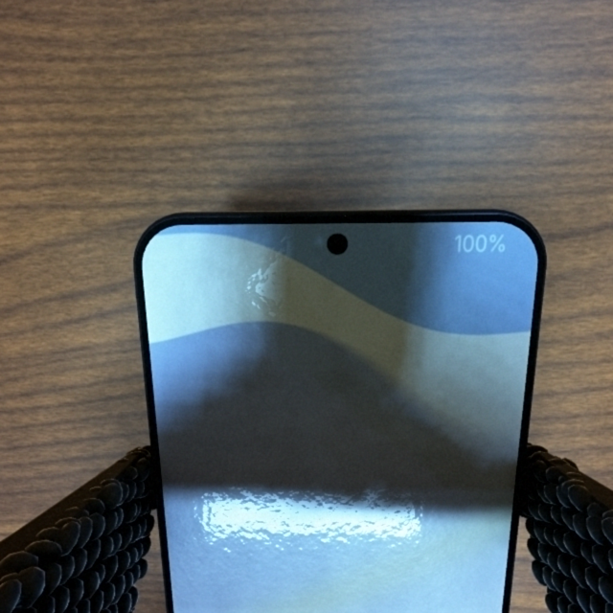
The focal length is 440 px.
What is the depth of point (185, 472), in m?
0.090
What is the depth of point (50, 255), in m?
0.153
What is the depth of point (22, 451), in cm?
17.1
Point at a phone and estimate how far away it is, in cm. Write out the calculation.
Position in the image: (330, 413)
Endpoints: (146, 410), (531, 410)
Span in the image = 531 - 146 = 385 px
True span ~ 7.5 cm
Depth = focal length * true span / span in the image = 440 * 7.5 / 385 = 8.6 cm
